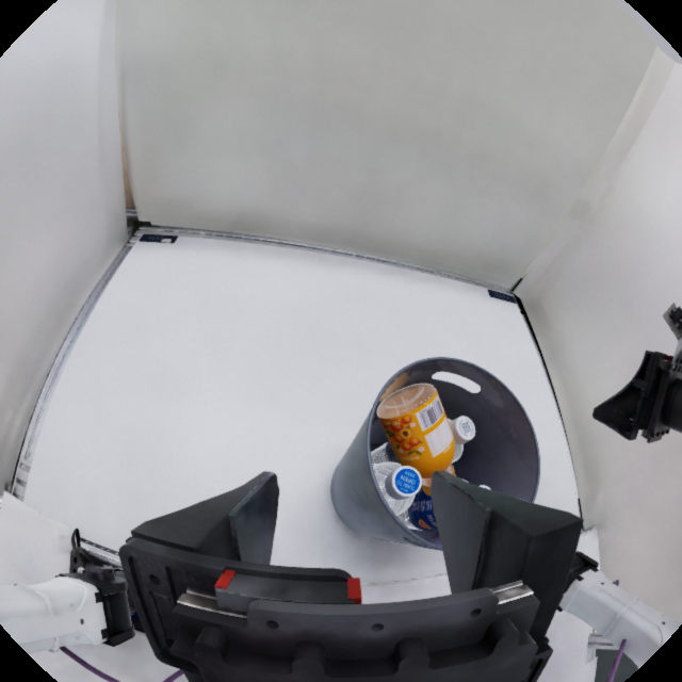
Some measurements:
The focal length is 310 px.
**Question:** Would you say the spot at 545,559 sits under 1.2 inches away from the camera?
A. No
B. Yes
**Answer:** A

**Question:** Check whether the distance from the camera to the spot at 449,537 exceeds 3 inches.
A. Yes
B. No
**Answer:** A

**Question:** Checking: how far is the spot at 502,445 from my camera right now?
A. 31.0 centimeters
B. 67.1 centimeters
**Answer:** A

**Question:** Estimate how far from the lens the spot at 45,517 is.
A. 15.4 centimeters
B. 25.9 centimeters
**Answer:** B

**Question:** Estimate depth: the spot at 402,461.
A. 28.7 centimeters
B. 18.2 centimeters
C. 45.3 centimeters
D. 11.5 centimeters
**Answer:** A

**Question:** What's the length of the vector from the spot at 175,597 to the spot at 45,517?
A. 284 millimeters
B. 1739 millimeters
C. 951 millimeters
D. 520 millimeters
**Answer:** D

